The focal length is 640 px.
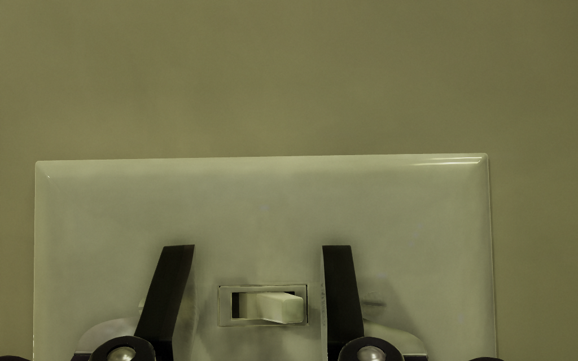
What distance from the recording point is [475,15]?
7.18 inches

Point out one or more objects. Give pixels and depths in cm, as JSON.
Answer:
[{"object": "light switch toggle", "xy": [263, 303], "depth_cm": 16.8}]

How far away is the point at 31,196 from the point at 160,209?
3.8 cm

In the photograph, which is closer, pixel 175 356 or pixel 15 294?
pixel 175 356

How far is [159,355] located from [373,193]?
0.07 m

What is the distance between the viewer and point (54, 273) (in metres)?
0.17

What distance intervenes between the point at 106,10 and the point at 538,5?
124 millimetres

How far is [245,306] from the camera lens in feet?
0.56

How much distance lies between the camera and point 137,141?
0.18 m

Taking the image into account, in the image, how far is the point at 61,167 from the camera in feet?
0.58

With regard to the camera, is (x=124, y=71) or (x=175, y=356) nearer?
(x=175, y=356)

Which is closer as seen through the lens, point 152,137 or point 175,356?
point 175,356

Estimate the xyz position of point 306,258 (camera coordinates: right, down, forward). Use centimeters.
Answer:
(0.5, 2.1, 17.3)

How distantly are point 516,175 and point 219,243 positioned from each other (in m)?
0.09

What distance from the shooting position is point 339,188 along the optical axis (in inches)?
6.81

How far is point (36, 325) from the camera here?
6.80 inches

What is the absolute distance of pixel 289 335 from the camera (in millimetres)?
171

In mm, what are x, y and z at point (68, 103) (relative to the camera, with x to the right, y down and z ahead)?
(-62, -22, 181)
